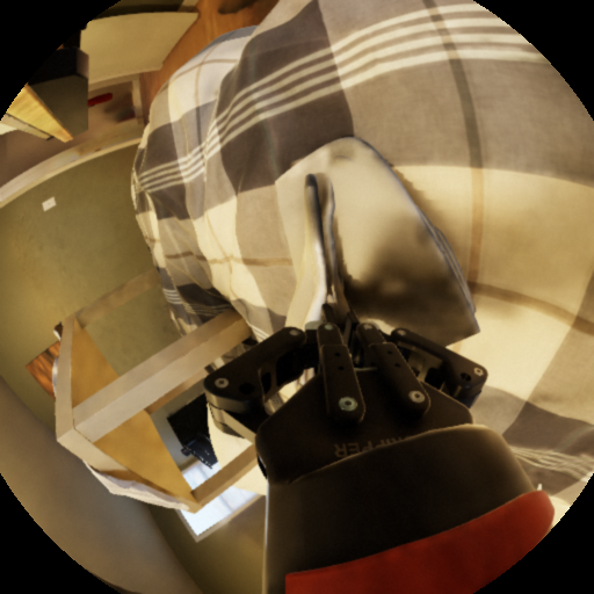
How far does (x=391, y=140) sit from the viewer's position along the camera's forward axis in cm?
11.0

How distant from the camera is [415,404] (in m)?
0.07

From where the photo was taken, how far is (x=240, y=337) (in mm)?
448

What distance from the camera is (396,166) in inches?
4.52

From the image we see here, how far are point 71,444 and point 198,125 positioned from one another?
534 mm

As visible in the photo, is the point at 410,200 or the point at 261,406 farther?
the point at 410,200

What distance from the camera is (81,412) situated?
0.25 meters

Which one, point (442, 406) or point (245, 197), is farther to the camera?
point (245, 197)

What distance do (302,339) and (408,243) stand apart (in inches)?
2.97

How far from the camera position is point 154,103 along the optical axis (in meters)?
0.24

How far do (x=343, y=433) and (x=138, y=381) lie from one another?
38.4 cm

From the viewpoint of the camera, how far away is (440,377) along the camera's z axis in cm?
10.9

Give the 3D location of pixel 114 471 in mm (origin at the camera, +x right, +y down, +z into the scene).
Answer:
(-361, 345, 278)

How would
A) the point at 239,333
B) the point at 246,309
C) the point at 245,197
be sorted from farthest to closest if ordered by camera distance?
the point at 239,333 → the point at 246,309 → the point at 245,197

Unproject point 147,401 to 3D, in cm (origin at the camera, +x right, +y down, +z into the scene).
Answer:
(-25.6, 18.1, 32.6)

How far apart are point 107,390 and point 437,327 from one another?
464 mm

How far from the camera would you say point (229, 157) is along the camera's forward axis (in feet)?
0.69

